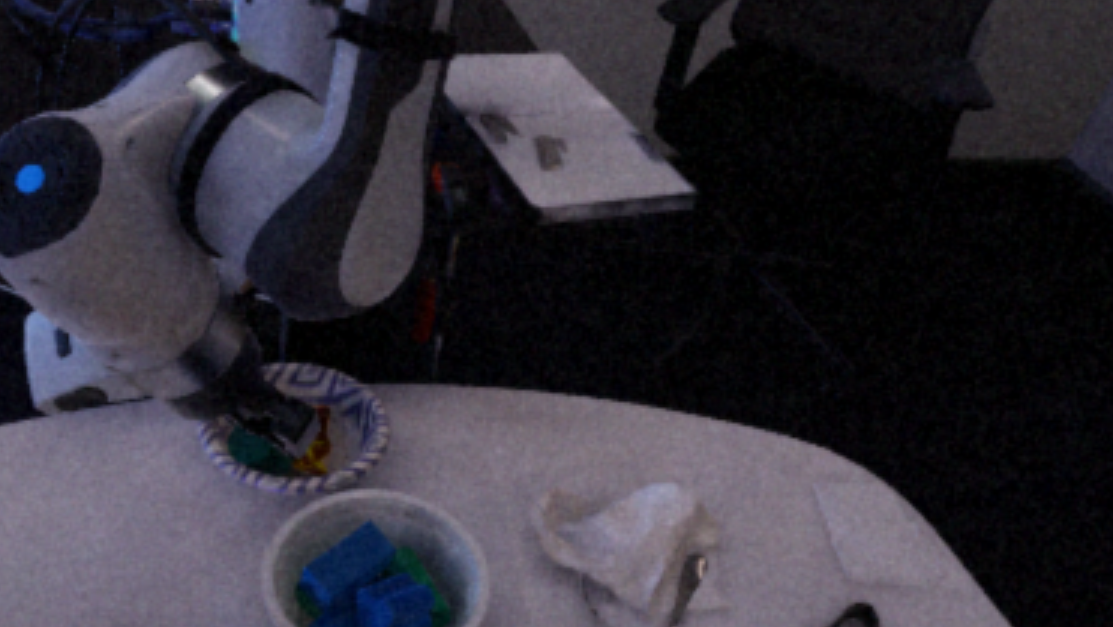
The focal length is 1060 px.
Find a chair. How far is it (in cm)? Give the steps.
Pixel: (802, 106)
Edges: (663, 72), (947, 154)
Apparent size = √((947 - 663)² + (154 - 72)²) = 296 px
Real size ≈ 59.5 cm
Depth = focal length × real size / apparent size = 1060 × 59.5 / 296 = 213.1 cm
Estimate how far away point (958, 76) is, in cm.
192.8
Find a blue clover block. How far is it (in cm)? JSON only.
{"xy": [379, 604], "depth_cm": 69.6}
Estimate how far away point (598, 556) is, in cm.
82.0
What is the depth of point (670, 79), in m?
2.221
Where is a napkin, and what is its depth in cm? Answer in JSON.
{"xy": [886, 553], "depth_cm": 89.9}
